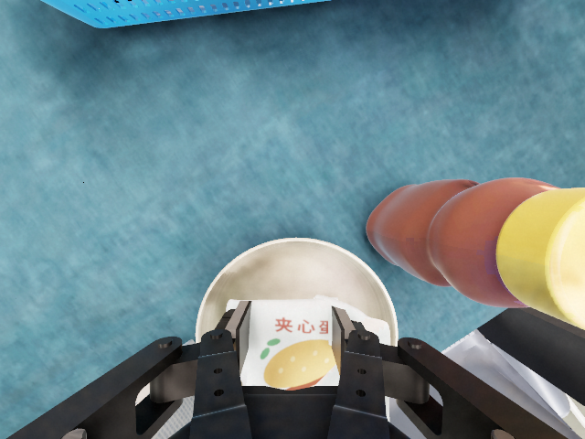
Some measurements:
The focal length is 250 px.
In this picture, how far from the camera is pixel column 11, row 32? Give it in centimetres.
Answer: 18.7 centimeters.
Pixel column 484, row 385 is it farther from camera than pixel column 239, row 0? Reply YES or NO.
Answer: NO
How far does the camera sit from pixel column 196, row 158? Give it in centimetres.
Answer: Depth: 19.4 centimeters.
Which of these is closer to the viewer: pixel column 0, row 231 or pixel column 485, row 220?
Answer: Pixel column 485, row 220, it seems.
How far back from the lens is pixel column 35, row 48? Give it in centimetres.
Answer: Maybe 18.8 centimeters.
